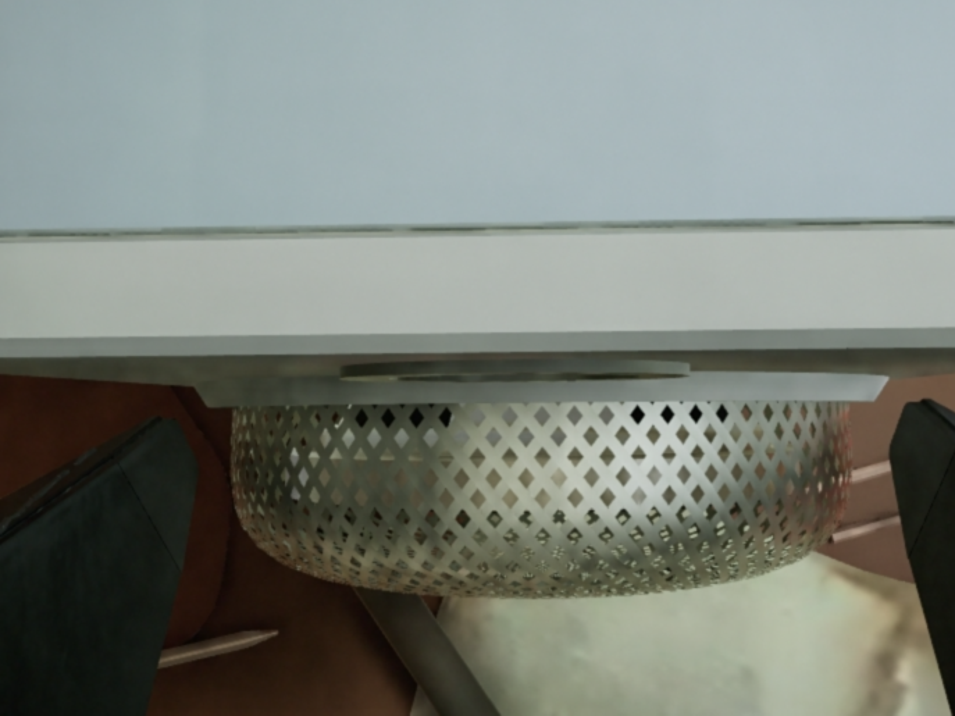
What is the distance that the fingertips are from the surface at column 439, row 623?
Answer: 9.6 centimeters
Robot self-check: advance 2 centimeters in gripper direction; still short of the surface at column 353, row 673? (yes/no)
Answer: no
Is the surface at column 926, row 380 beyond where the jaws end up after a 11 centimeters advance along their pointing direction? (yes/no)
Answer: no
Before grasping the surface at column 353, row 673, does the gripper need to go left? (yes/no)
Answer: yes
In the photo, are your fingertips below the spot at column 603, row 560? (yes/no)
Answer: no
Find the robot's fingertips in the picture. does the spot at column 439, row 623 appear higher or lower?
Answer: lower
